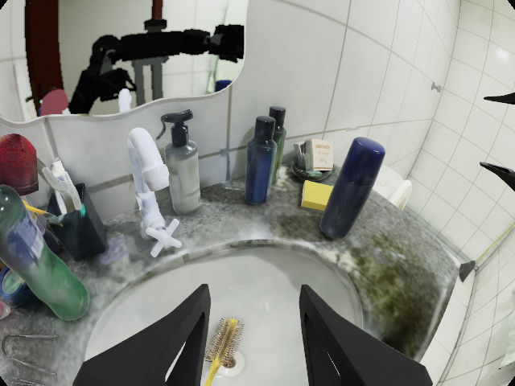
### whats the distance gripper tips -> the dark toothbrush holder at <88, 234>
The fingertips are 27 cm from the dark toothbrush holder.

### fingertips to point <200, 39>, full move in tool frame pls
In the end effector's frame, the offset from the fingertips to point <200, 39> is 8 cm left, 20 cm up and 23 cm forward.

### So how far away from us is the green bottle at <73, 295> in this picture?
I'd say 17 cm.

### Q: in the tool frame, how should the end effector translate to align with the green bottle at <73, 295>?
Just 22 cm left and 9 cm down.

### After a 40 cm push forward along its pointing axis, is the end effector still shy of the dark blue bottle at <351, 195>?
no

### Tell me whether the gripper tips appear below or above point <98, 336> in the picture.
In the picture, the gripper tips are above point <98, 336>.

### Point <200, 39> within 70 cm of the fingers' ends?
yes

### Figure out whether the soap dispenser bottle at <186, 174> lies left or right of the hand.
Left, no doubt.

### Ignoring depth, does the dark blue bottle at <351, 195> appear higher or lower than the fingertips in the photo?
In the photo, the dark blue bottle at <351, 195> appears higher than the fingertips.

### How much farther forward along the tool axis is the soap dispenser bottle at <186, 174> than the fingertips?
About 21 cm, forward only.

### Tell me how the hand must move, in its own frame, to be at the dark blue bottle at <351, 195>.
In the end effector's own frame, reaching the dark blue bottle at <351, 195> takes a move of 13 cm right, 2 cm down and 19 cm forward.

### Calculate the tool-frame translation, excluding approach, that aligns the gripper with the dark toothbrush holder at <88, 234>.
The alignment correction needed for the dark toothbrush holder at <88, 234> in the gripper frame is 23 cm left and 5 cm down.

